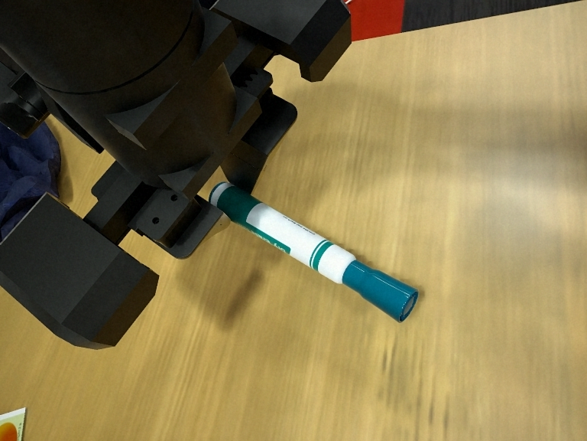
In terms of distance from the camera, by what margin does the marker at pixel <297, 243> exceed pixel <310, 66>? -> Roughly 3.6 cm farther from the camera.
In terms of distance from the camera, by what margin does pixel <427, 119> exceed pixel <436, 375>? -> Roughly 8.2 cm farther from the camera.
In terms of distance from the camera, by what margin does pixel <462, 186> exceed pixel <459, 403>? -> Roughly 5.7 cm farther from the camera.
Which one is less deep in the scene, pixel <290, 259> or pixel <536, 405>? -> Pixel <536, 405> is nearer.
